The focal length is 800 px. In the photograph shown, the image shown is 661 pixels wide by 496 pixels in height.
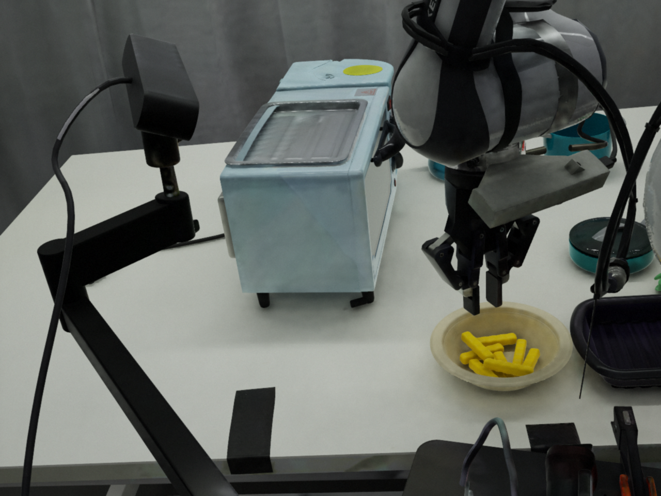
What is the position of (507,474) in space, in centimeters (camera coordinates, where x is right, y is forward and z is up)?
(16.3, 73.2, -20.8)

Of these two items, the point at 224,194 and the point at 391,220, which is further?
the point at 391,220

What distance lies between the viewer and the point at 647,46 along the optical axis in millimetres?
1664

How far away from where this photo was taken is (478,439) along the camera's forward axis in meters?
0.630

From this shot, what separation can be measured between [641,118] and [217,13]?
0.902 m

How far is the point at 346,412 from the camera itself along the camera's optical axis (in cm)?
88.8

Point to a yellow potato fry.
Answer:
[468, 337]

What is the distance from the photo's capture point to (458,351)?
946 mm

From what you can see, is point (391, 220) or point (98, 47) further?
point (98, 47)

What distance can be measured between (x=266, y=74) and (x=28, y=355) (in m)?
0.948

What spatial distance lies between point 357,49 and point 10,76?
30.00 inches

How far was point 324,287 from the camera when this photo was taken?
1047mm

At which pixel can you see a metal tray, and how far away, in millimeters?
[331,123], 1123 millimeters

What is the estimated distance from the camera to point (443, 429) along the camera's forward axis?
2.776ft

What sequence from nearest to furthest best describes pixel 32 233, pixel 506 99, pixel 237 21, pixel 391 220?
pixel 506 99
pixel 391 220
pixel 32 233
pixel 237 21

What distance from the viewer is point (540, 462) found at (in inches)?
29.12

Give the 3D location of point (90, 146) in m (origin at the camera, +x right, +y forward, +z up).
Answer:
(-0.559, 1.856, 0.235)

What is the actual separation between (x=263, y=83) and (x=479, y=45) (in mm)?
1279

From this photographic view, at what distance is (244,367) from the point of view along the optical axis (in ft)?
3.223
